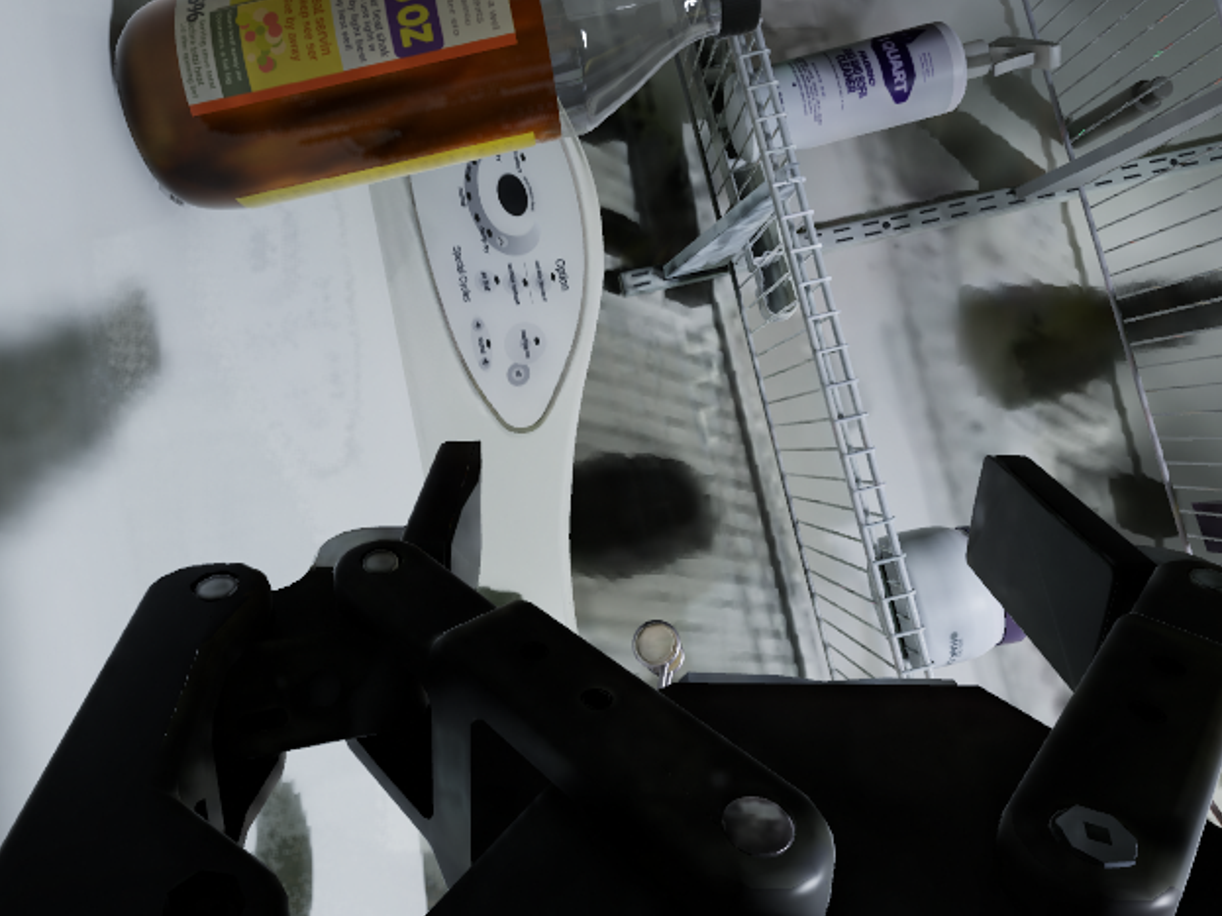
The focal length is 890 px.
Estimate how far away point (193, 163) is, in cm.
25.8
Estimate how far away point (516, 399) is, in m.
0.638
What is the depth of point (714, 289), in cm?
97.5
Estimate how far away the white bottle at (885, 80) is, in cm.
78.2
